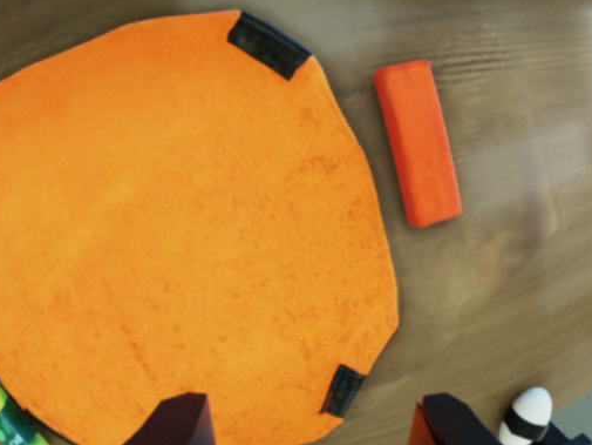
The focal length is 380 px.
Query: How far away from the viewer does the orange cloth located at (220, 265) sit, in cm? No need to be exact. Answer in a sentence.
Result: The camera is separated from the orange cloth located at (220, 265) by 20 centimeters.
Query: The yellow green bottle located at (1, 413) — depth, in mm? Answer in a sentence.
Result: The camera sees the yellow green bottle located at (1, 413) at a depth of 194 millimeters.
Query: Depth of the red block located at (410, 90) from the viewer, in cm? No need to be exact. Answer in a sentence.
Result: Seen from the camera, the red block located at (410, 90) lies at a depth of 18 centimeters.
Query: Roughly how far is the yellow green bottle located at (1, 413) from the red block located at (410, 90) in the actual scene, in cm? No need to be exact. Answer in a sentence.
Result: The actual distance between the yellow green bottle located at (1, 413) and the red block located at (410, 90) is close to 35 centimeters.
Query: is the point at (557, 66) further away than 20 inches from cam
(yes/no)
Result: no
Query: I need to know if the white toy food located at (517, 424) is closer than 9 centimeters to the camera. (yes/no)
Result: no
